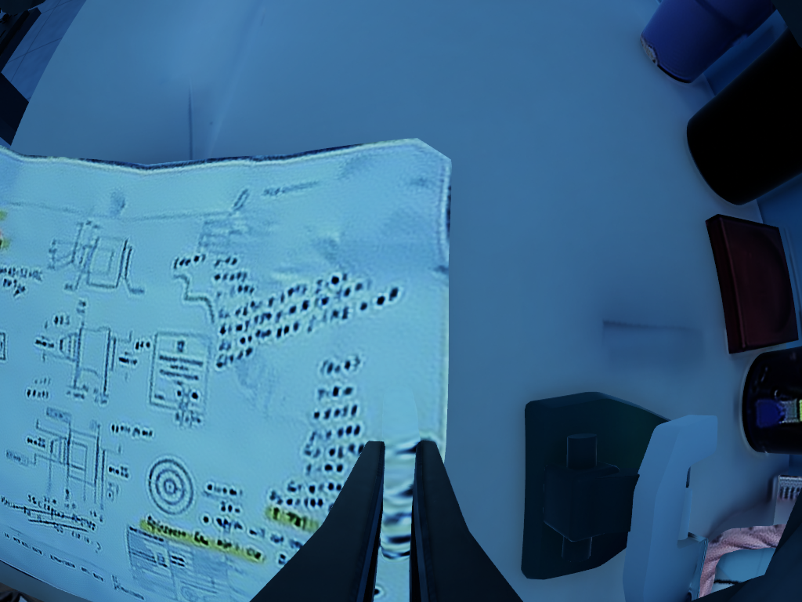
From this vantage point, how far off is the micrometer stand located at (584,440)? 6 inches.
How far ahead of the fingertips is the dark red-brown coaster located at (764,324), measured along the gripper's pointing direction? 4 inches.
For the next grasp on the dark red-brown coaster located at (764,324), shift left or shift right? Right.
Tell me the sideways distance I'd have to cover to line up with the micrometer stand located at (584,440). Right 3 inches.
